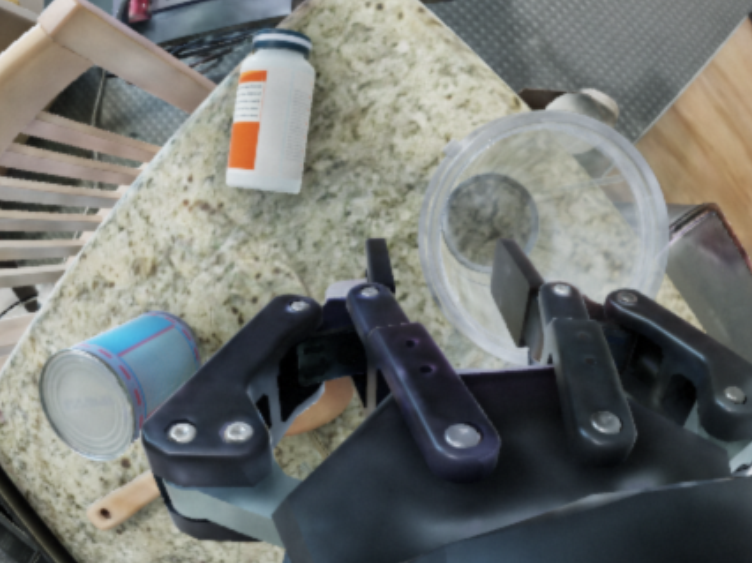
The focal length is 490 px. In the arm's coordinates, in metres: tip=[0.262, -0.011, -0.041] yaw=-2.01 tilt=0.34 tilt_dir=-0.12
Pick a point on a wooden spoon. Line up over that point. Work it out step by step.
Wooden spoon: at (101, 514)
Where the gripper would land: (439, 259)
Error right in the image ≈ -0.291 m
Error up in the image ≈ -0.266 m
Image right, in the arm's axes = (cos(yaw), sin(yaw)) = (cos(-2.01), sin(-2.01)) = (-0.425, -0.905)
Image up, in the arm's axes = (-sin(yaw), cos(yaw)) = (0.905, -0.425)
Move = error right × image right + error up × image up = -0.291 × (-0.425, -0.905) + (-0.266) × (0.905, -0.425) = (-0.117, 0.376) m
New position = tip + move = (0.262, -0.011) + (-0.117, 0.376) = (0.145, 0.365) m
Length of the move = √((-0.117)² + 0.376²) = 0.394 m
Lined up to begin with (within 0.02 m)? 0.394 ≥ 0.02, so no
